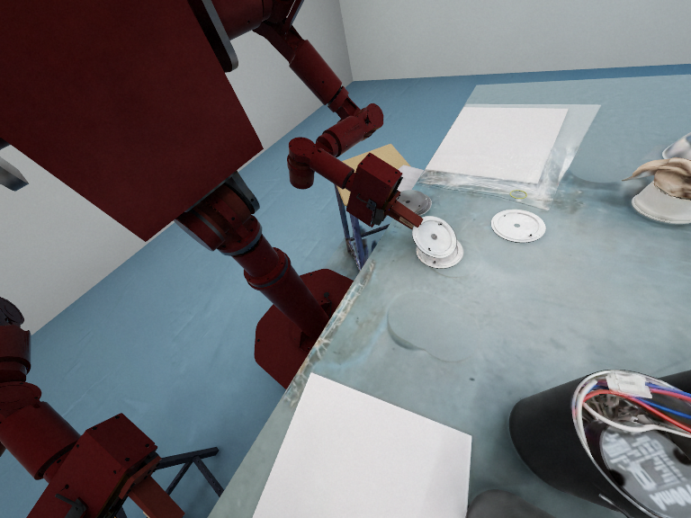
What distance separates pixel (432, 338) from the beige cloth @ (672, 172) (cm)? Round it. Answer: 50 centimetres.
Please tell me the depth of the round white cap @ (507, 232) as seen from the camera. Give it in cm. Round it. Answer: 48 centimetres.
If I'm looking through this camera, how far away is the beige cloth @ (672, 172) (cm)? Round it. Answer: 40 centimetres.
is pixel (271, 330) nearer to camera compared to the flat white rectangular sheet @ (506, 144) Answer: No.
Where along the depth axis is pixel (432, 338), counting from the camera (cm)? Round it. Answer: 39 centimetres.
